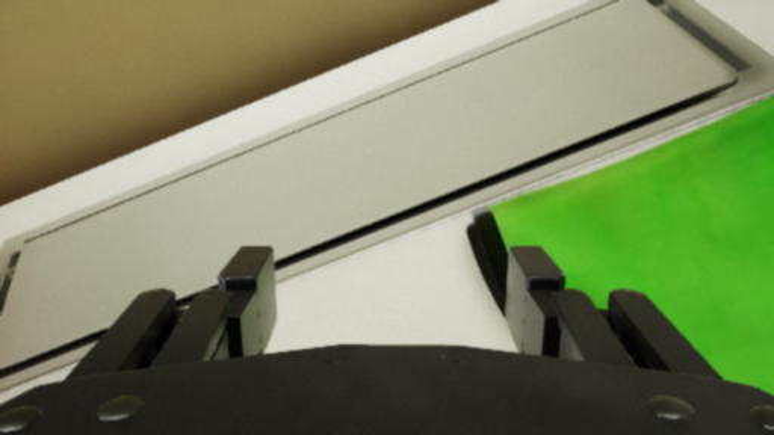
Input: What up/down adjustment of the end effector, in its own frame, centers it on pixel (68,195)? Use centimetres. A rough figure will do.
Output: down by 5 cm
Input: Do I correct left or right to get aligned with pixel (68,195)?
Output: left
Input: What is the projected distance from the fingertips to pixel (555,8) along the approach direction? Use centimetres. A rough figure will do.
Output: about 32 cm
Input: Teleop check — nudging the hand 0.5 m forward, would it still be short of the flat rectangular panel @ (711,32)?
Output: no
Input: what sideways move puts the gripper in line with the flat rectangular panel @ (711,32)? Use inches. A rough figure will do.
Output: right by 7 in
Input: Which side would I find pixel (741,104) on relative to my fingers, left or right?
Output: right
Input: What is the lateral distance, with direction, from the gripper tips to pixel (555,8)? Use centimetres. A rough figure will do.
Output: right by 12 cm
